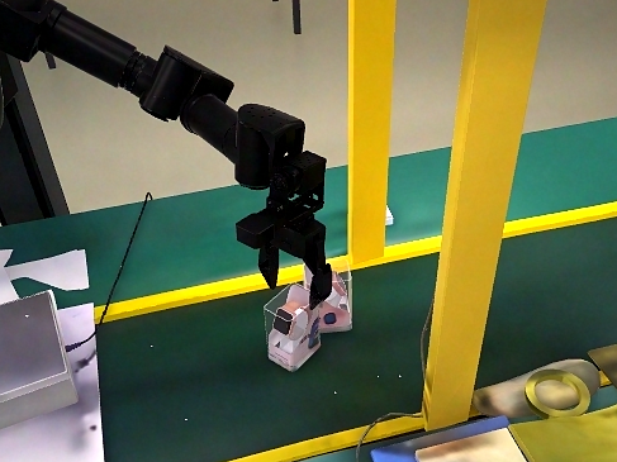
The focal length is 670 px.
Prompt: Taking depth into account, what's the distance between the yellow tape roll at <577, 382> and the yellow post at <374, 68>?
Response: Somewhere around 0.65 m.

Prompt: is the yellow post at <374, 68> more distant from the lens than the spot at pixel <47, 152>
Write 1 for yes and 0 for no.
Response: 0

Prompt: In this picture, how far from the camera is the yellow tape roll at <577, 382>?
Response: The camera is 1.15 m from the yellow tape roll at <577, 382>.

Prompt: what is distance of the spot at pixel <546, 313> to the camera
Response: Close to 1.34 m.

